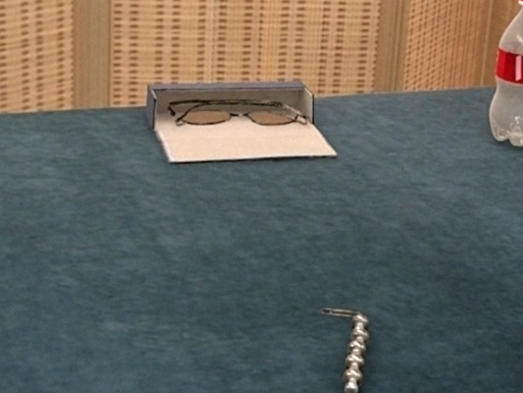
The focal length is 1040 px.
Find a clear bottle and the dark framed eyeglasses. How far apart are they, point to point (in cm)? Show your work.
Clear bottle: pixel (516, 118), depth: about 100.2 cm
Dark framed eyeglasses: pixel (213, 120), depth: about 103.7 cm
Offset across the image: about 29.4 cm
Depth offset = 103.7 - 100.2 = 3.5 cm
Straight-line distance = sqrt(offset across the image^2 + depth offset^2) = sqrt(29.4^2 + 3.5^2) = 29.6 cm
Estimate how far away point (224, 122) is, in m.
1.039
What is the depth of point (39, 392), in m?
0.579
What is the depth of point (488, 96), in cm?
118.4
